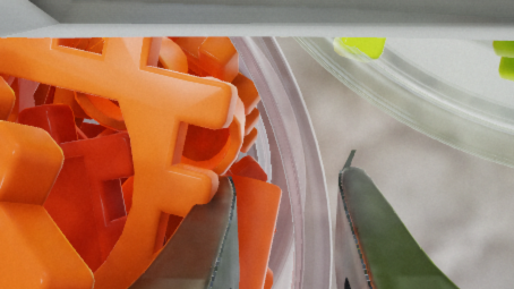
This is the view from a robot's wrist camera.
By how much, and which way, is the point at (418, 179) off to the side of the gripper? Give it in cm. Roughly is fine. right by 4
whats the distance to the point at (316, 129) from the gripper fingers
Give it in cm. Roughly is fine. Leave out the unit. 8
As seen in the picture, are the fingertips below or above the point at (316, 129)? below
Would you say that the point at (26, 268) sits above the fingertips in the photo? no
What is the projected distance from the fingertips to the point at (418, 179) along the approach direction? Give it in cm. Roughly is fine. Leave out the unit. 6
